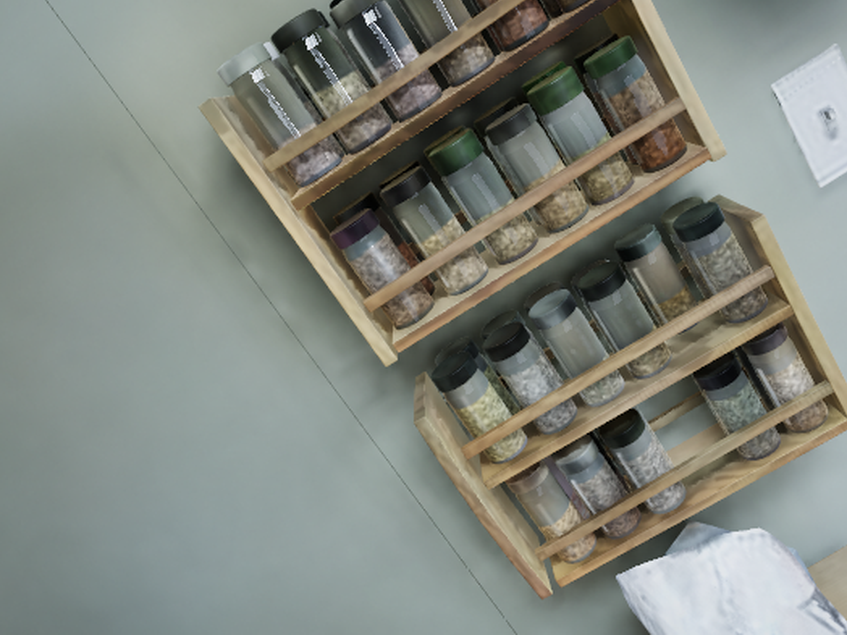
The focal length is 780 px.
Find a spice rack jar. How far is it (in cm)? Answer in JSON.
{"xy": [552, 509], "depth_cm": 70.6}
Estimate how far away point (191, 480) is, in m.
0.760
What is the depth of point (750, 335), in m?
0.655
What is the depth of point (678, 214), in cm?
68.1
